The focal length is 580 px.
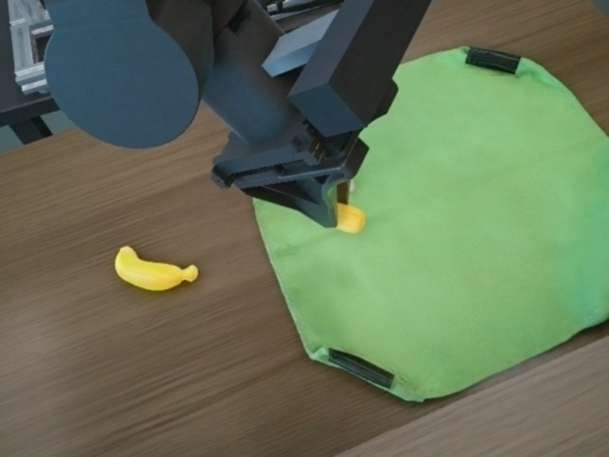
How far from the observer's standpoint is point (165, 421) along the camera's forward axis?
0.39m

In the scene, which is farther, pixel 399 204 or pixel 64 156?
pixel 64 156

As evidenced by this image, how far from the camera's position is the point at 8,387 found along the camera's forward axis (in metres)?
0.41

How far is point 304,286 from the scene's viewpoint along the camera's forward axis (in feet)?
1.40

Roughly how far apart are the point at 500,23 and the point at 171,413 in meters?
0.46

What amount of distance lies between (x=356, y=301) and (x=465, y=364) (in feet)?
0.28

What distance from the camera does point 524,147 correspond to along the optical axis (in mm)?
476

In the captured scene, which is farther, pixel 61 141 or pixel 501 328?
pixel 61 141

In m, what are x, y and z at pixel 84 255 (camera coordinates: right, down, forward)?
(-0.176, 0.022, 0.462)

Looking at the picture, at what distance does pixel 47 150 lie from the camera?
526 millimetres

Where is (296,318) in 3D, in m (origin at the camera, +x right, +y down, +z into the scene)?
(-0.006, 0.064, 0.413)

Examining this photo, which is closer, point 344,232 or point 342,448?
point 342,448

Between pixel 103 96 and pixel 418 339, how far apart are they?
26.8 centimetres

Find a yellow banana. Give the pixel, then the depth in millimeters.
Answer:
(159, 277), 423 millimeters

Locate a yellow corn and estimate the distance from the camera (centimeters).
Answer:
(345, 222), 39.7 centimeters

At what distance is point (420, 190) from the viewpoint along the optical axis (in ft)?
1.52

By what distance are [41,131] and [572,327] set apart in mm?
586

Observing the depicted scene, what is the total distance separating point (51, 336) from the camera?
0.43 m

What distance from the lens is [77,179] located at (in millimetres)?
504
